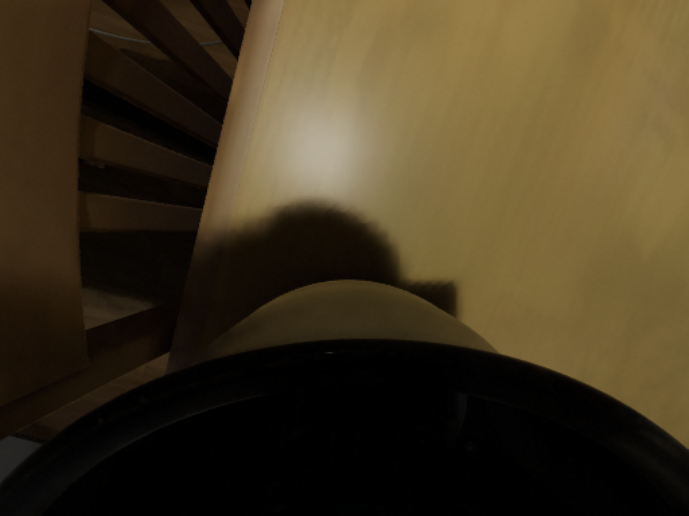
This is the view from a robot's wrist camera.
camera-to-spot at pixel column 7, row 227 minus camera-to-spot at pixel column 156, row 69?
-762 mm

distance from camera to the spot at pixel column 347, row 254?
203 mm

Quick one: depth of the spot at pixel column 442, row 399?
218 mm

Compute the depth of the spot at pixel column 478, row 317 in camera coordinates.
211 mm

